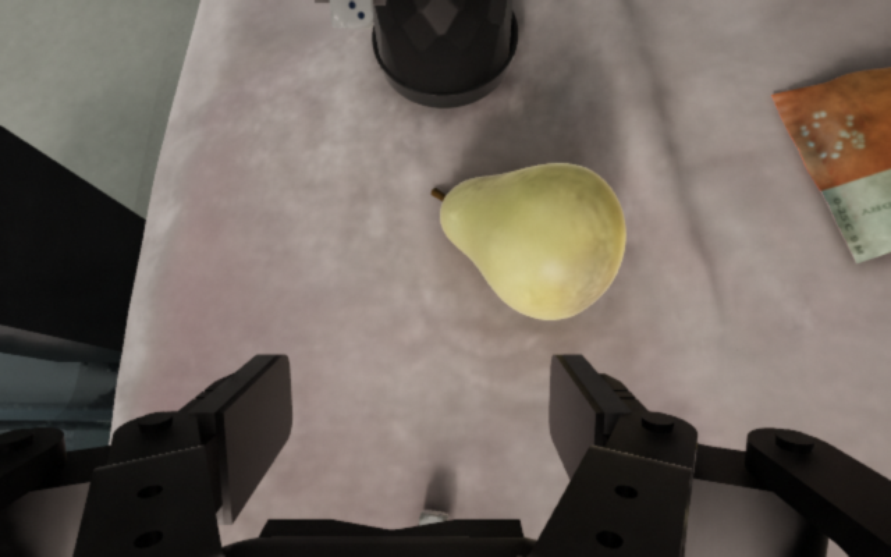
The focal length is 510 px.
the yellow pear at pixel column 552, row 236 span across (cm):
7.0
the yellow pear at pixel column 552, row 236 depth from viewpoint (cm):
20.1
